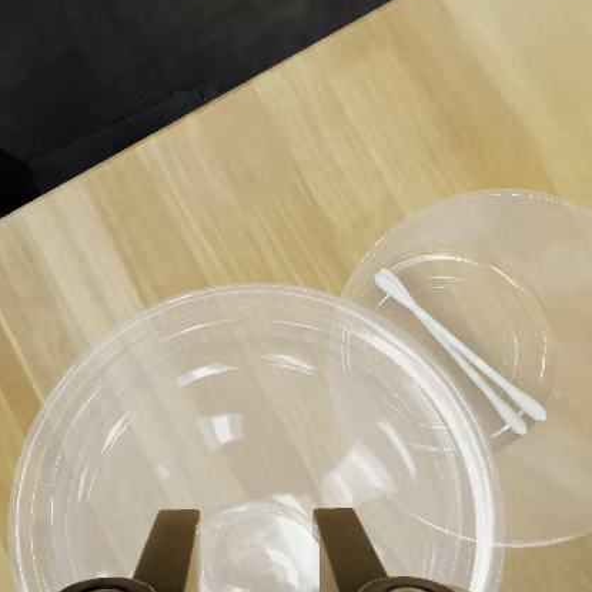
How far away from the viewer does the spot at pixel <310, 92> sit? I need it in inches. 11.1 inches
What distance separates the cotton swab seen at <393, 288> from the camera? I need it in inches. 10.3 inches
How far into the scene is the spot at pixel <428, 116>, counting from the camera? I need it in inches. 11.1 inches
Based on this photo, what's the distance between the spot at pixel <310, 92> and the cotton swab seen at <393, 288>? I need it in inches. 3.4 inches
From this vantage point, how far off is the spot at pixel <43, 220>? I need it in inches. 11.1 inches
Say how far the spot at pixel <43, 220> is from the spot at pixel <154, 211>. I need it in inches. 1.8 inches
